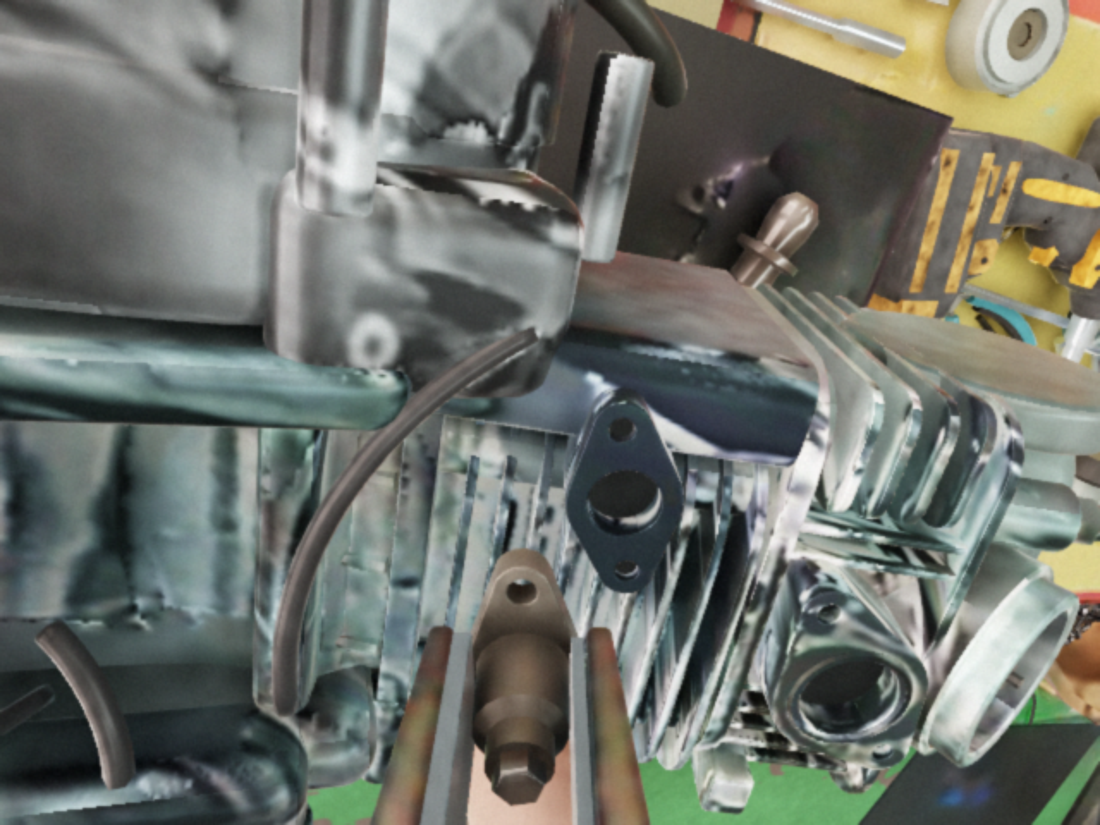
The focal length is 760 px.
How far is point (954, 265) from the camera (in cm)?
51.3
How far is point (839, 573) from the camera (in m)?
0.17
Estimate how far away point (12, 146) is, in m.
0.12
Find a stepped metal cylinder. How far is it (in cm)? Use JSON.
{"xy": [772, 234], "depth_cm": 35.0}
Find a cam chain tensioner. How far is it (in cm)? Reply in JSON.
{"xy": [513, 628], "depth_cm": 13.1}
